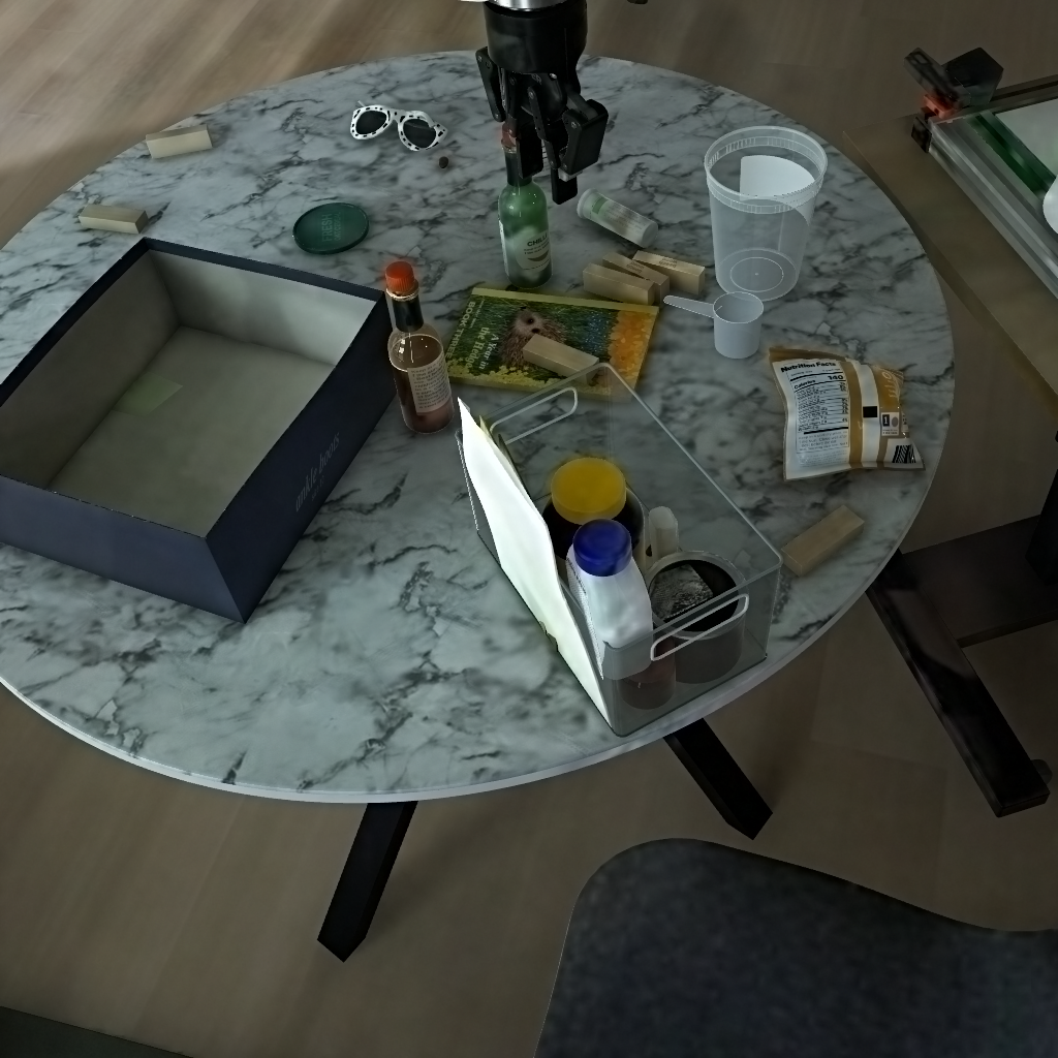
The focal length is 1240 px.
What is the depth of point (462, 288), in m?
1.296
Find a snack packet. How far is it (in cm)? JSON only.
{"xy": [861, 398], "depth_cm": 105.2}
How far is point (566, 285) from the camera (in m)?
1.285
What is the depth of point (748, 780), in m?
1.678
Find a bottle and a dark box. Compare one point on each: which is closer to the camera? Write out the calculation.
Bottle: pixel (426, 409), depth ≈ 113.9 cm
Dark box: pixel (168, 362), depth ≈ 126.0 cm
Compare the depths: 113.9 < 126.0
Closer to the camera: bottle
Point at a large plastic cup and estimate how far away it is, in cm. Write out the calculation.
Position in the image: (763, 258)
Opposite edges: (709, 198), (810, 224)
Span in the image = sqrt((810 - 709)^2 + (224 - 198)^2) = 104 px
Actual span ≈ 10.0 cm
Distance from the camera = focal length * actual span / span in the image = 1240 * 10.0 / 104 = 119.2 cm
